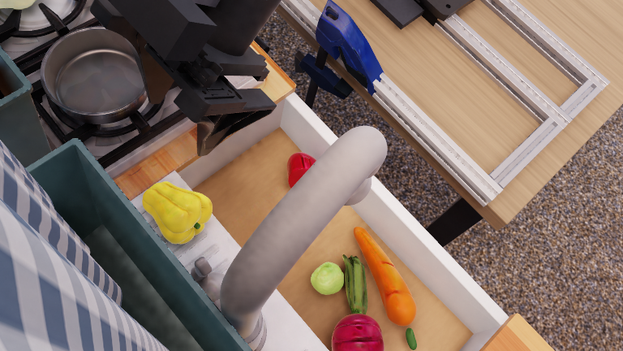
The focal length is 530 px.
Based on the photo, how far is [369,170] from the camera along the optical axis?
28.8 centimetres

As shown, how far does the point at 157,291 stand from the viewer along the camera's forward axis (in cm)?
41.5

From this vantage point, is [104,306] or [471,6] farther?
[471,6]

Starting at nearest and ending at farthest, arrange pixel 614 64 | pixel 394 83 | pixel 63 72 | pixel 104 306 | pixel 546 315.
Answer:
1. pixel 104 306
2. pixel 63 72
3. pixel 394 83
4. pixel 614 64
5. pixel 546 315

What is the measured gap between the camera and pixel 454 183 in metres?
0.579

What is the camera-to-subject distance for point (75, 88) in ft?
1.638

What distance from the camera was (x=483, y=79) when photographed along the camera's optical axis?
62.3 centimetres

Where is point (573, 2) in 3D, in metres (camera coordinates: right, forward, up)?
(0.343, 0.695, 0.226)

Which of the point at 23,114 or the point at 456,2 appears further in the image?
the point at 456,2

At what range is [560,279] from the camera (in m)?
1.113

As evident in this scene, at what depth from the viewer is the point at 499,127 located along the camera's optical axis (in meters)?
0.599

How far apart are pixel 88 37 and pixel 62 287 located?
1.588ft

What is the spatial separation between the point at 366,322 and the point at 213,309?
243mm

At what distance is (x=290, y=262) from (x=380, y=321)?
33.8 cm

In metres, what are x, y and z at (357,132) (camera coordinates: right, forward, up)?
(0.026, 0.296, 0.024)

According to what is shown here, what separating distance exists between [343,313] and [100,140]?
30.3 cm

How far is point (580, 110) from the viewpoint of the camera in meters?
0.601

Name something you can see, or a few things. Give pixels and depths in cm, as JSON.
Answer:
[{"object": "tap spout", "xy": [268, 254], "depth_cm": 25.9}, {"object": "yellow bell pepper", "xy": [184, 218], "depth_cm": 45.3}, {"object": "orange carrot", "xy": [382, 266], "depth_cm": 56.6}, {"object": "dark pink beet", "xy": [366, 335], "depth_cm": 50.6}, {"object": "light green vegetable", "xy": [323, 275], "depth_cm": 55.0}]
